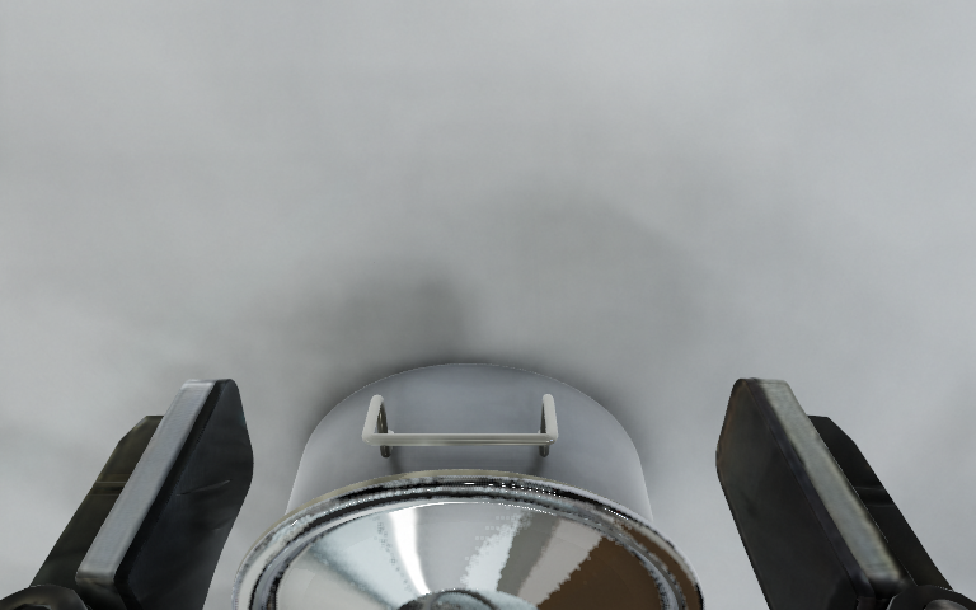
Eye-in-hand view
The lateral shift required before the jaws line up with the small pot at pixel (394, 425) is 1.9 cm left.
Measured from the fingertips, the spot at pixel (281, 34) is 6.7 cm away.
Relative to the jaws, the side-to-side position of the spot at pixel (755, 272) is 5.5 cm right.
